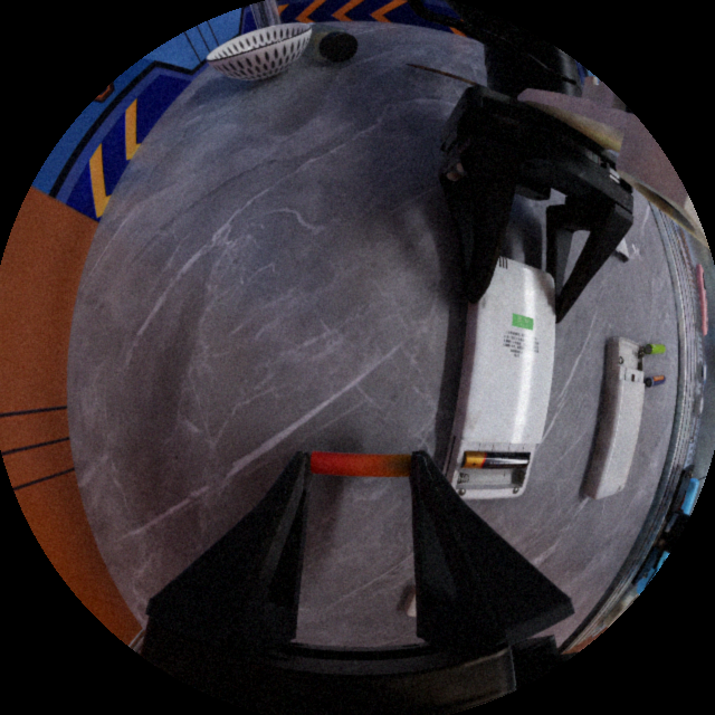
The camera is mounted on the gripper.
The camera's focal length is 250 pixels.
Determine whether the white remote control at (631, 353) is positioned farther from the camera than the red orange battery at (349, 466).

yep

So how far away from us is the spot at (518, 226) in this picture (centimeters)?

It's 13 cm away.

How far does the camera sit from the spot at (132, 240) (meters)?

0.14 m, roughly.

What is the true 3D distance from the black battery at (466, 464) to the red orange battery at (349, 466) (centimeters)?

The distance is about 6 cm.

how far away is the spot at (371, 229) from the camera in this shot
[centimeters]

It's 14 cm away.

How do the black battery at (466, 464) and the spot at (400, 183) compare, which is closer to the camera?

It's the black battery at (466, 464).

